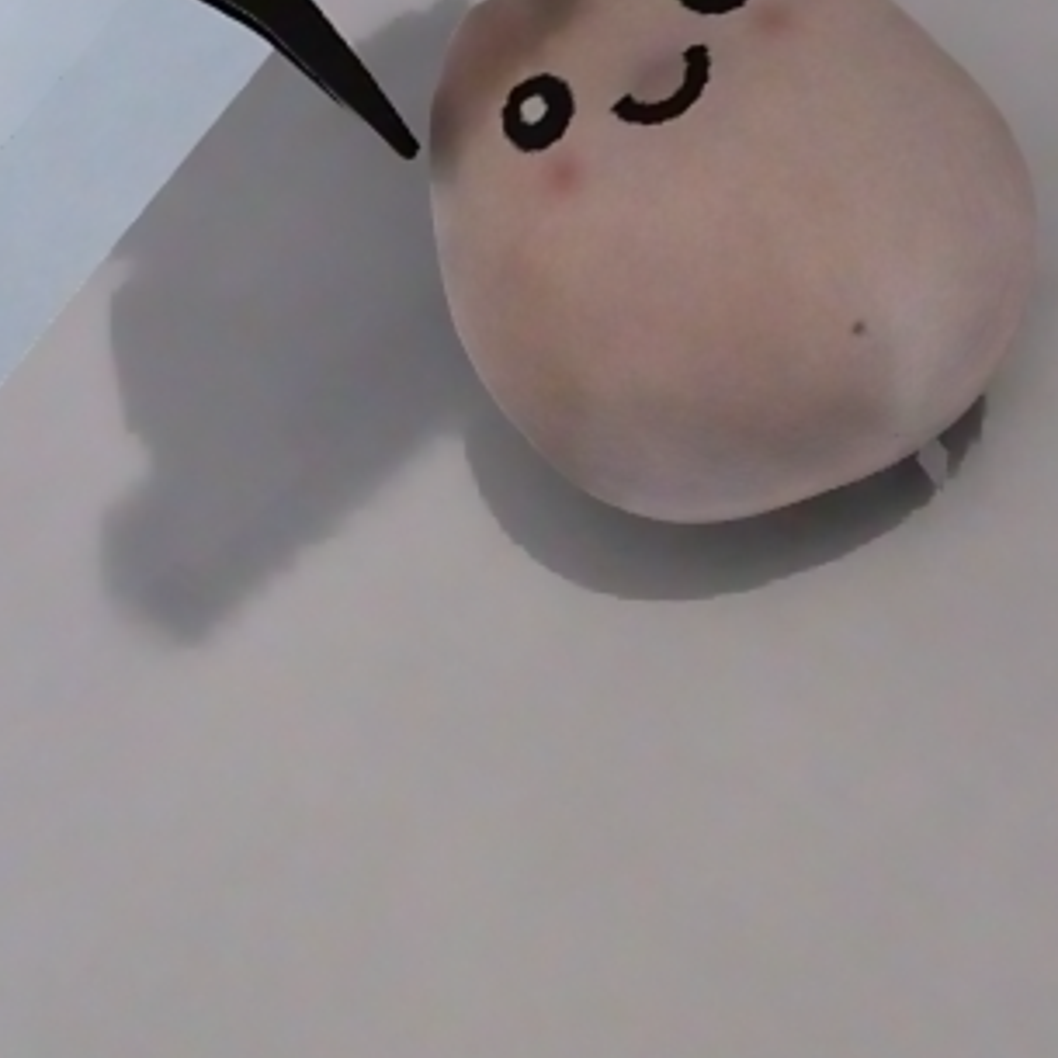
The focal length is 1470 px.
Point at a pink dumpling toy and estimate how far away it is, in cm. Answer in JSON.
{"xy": [688, 164], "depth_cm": 19.7}
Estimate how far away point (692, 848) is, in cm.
23.4
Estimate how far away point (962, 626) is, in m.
0.23
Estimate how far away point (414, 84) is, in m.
0.31
